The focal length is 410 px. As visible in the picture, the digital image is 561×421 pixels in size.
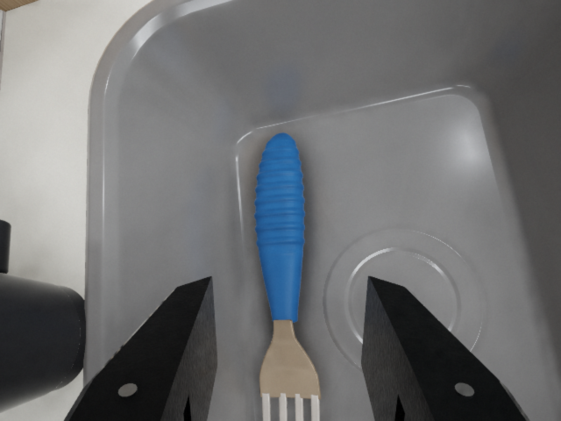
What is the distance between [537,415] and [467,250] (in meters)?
0.063

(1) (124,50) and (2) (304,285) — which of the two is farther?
(2) (304,285)

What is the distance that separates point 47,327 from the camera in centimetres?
12.1

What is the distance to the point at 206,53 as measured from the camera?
172mm

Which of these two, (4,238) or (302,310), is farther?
(302,310)

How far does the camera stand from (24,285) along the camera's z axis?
4.82 inches

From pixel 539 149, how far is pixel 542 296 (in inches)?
2.17

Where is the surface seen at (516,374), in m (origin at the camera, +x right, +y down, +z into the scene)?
(0.089, 0.061, 0.154)

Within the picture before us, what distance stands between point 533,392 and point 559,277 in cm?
4.4

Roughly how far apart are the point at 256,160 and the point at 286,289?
0.067 meters

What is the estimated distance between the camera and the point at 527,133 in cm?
15.7

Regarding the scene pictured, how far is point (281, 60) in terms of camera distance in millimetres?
175

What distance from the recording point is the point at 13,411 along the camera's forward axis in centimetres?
14.4

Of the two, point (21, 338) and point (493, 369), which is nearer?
point (21, 338)

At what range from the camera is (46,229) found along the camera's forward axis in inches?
6.18

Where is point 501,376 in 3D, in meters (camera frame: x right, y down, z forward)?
(0.084, 0.063, 0.155)

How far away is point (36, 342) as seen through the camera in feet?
0.378
